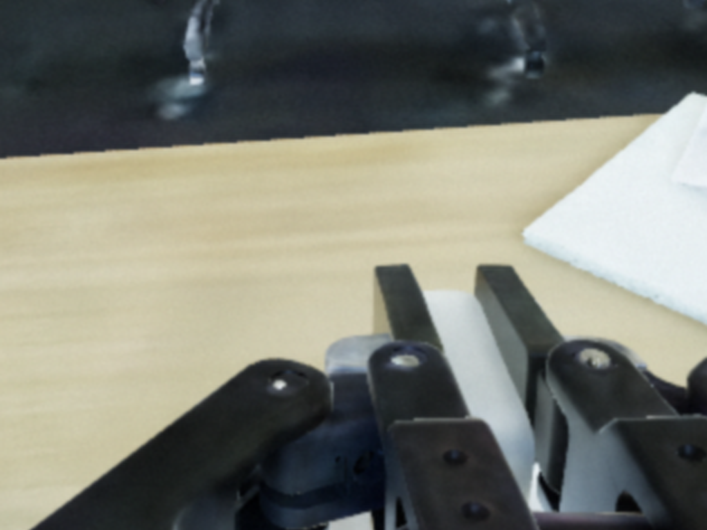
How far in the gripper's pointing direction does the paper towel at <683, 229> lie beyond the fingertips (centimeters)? 20.9 centimeters.
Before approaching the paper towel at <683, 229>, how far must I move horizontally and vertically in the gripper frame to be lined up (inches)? Right 6.2 inches, then down 2.2 inches.
